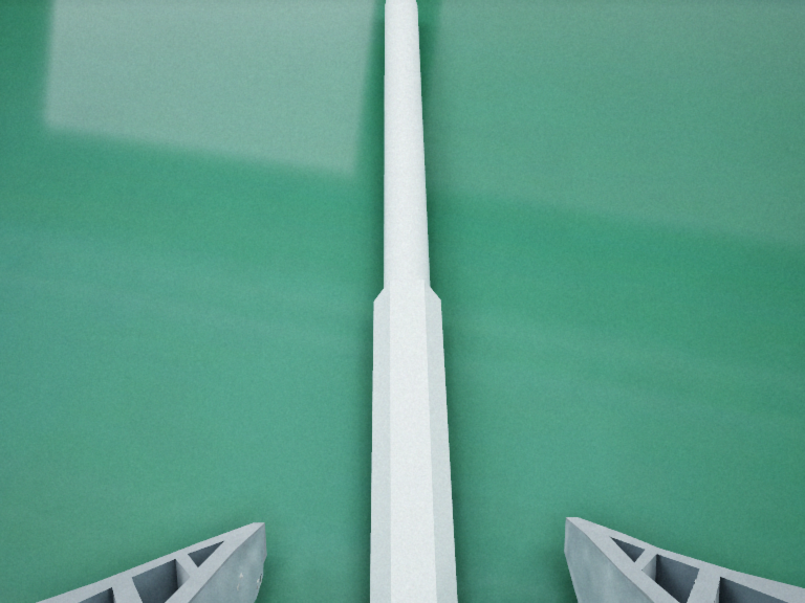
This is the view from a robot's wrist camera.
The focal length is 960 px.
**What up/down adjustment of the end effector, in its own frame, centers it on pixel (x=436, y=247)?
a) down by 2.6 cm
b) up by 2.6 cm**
b) up by 2.6 cm

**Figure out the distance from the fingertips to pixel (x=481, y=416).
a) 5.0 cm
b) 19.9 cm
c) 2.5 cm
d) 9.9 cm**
c) 2.5 cm

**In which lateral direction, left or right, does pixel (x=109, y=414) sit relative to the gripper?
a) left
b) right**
a) left

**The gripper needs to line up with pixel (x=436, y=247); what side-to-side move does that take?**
right by 0.4 cm

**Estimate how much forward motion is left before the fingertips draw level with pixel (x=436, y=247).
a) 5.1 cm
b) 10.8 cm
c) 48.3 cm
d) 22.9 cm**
a) 5.1 cm

